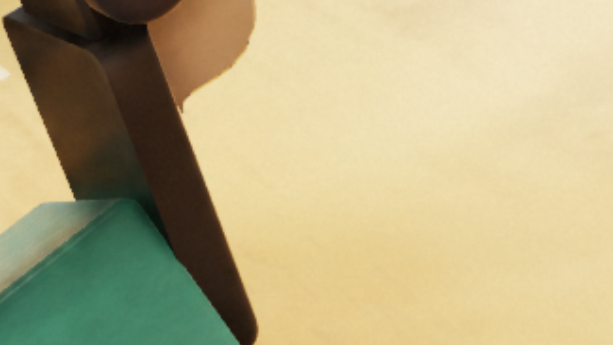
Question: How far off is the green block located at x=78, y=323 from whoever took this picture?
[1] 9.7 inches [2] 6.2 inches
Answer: [1] 9.7 inches

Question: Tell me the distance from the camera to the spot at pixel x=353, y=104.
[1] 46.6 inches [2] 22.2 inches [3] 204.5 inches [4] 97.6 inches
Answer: [2] 22.2 inches

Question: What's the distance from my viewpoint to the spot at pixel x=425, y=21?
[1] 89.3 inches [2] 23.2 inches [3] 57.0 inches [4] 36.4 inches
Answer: [2] 23.2 inches

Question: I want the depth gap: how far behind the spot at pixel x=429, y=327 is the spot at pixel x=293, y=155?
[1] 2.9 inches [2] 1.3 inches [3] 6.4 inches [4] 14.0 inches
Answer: [1] 2.9 inches

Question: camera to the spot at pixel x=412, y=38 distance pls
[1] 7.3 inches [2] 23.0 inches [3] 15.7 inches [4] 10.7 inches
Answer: [2] 23.0 inches

